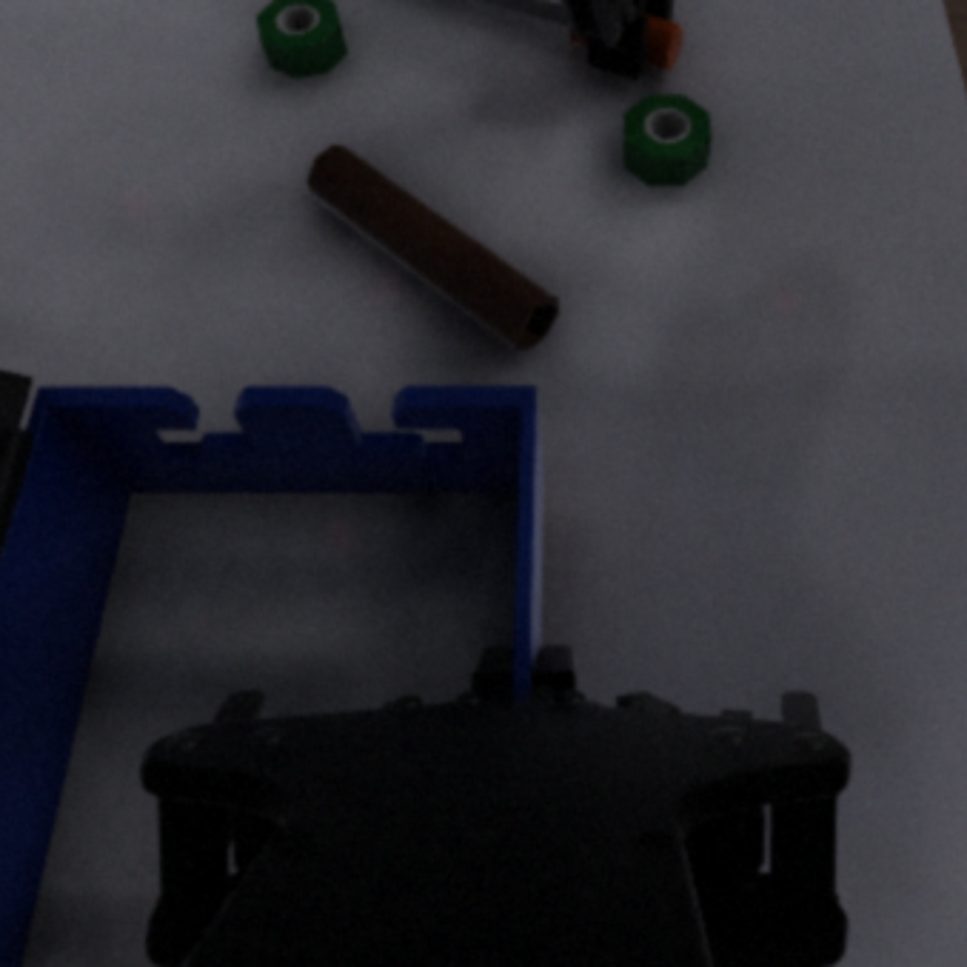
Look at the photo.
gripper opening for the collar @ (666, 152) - 26 millimetres
